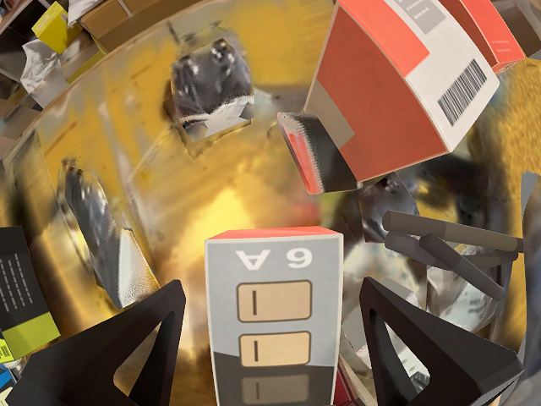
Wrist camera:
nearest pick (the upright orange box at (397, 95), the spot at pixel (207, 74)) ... The upright orange box at (397, 95).
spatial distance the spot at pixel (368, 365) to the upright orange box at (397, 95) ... 12.5 cm.
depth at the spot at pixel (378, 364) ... 8.0 cm.
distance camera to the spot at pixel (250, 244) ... 9.1 cm.
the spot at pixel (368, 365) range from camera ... 10.4 cm.
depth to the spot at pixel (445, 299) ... 12.5 cm.
